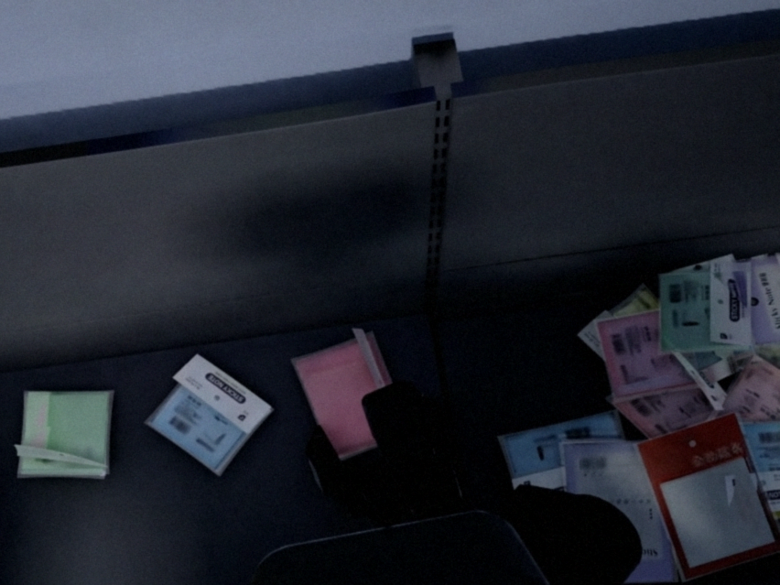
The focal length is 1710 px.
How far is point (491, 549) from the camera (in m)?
0.877
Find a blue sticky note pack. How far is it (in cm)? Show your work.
Position in the image: (189, 427)
Edges: (173, 389), (243, 439)
Size in pixels = √((243 - 173)² + (439 - 389)²) = 86 px
True size ≈ 8.2 cm
Distance from the camera = focal length · true size / size in pixels = 1710 · 8.2 / 86 = 163.0 cm
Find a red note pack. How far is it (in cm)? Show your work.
Position in the image: (749, 528)
Edges: (685, 427), (735, 565)
Size in pixels = √((735 - 685)² + (565 - 427)²) = 147 px
True size ≈ 12.8 cm
Distance from the camera = focal length · true size / size in pixels = 1710 · 12.8 / 147 = 148.9 cm
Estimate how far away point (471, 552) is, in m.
0.877
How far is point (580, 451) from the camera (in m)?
1.542
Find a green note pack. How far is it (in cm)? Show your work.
Position in the image: (712, 306)
Edges: (658, 309), (750, 307)
Size in pixels = √((750 - 658)² + (309 - 307)²) = 92 px
True size ≈ 8.1 cm
Distance from the camera = focal length · true size / size in pixels = 1710 · 8.1 / 92 = 150.6 cm
